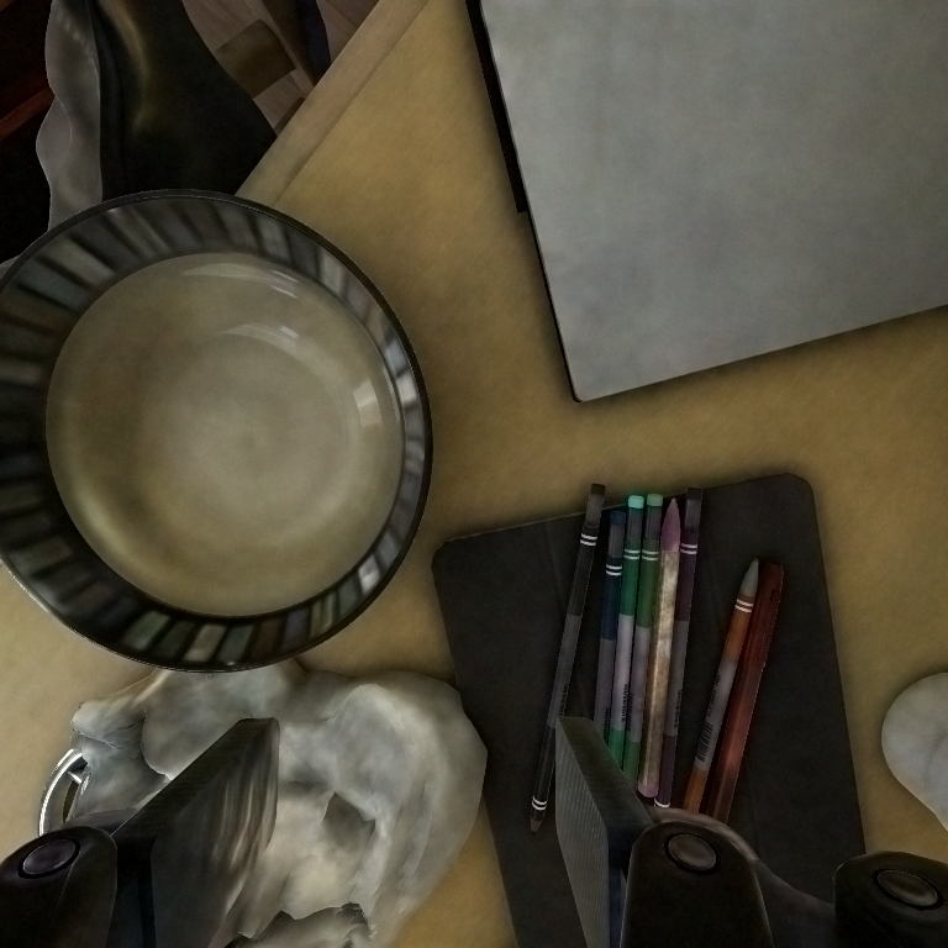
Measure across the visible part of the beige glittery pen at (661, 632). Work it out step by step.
Actual size ~ 15.4 cm
Edge pixels: (646, 796), (674, 498)
Size in pixels = sqrt((674 - 646)**2 + (796 - 498)**2) = 299 px
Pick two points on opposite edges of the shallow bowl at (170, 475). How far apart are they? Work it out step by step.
Actual size ~ 19.9 cm
Edge pixels: (216, 192), (216, 673)
Size in pixels = 673 - 192 = 481 px
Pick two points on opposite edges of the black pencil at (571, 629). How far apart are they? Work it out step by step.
Actual size ~ 19.0 cm
Edge pixels: (533, 836), (599, 483)
Size in pixels = sqrt((599 - 533)**2 + (836 - 483)**2) = 359 px
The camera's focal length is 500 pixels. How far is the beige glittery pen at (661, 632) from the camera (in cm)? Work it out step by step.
Depth = focal length * actual size / size in pixels = 500 * 15.4 / 299 = 25.8 cm
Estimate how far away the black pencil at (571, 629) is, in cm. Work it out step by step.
Depth = focal length * actual size / size in pixels = 500 * 19.0 / 359 = 26.5 cm
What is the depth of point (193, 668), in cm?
21.4
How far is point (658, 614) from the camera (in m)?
0.246
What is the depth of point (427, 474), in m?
0.202
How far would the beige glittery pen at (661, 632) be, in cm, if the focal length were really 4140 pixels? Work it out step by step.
Depth = focal length * actual size / size in pixels = 4140 * 15.4 / 299 = 213.2 cm
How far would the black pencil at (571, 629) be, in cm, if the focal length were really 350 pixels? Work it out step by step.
Depth = focal length * actual size / size in pixels = 350 * 19.0 / 359 = 18.5 cm
